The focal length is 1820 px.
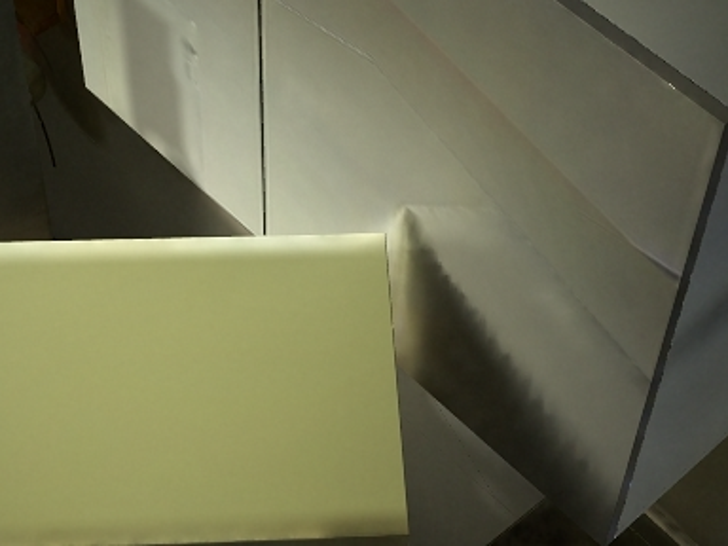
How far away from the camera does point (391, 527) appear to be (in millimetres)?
1798

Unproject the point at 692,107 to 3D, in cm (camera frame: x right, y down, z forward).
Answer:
(28.4, -14.3, 156.5)

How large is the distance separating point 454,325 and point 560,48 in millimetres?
537

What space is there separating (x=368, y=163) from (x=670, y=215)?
47.8 cm

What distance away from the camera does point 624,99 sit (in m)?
1.63

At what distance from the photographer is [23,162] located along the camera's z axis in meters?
2.72

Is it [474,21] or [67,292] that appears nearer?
[474,21]

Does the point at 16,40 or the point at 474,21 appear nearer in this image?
the point at 474,21

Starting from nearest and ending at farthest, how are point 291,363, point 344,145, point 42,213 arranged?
point 291,363, point 344,145, point 42,213

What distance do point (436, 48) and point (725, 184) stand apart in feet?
1.12

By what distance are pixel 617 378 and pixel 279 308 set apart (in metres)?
0.37

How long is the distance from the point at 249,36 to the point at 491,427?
55.0cm

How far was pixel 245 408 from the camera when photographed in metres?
1.88

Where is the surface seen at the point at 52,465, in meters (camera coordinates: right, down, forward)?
(-0.313, 0.193, 1.830)

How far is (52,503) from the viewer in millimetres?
1804

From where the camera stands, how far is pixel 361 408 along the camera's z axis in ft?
6.17

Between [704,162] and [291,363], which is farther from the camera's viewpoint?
[291,363]

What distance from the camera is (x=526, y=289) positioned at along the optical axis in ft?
6.40

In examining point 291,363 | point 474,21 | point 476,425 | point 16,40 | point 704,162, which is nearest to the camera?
point 704,162

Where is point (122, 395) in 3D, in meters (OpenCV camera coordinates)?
(-0.250, 0.126, 1.883)

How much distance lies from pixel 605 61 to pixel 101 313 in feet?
2.08

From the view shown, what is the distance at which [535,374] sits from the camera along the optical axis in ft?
6.70

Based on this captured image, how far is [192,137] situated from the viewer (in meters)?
2.38
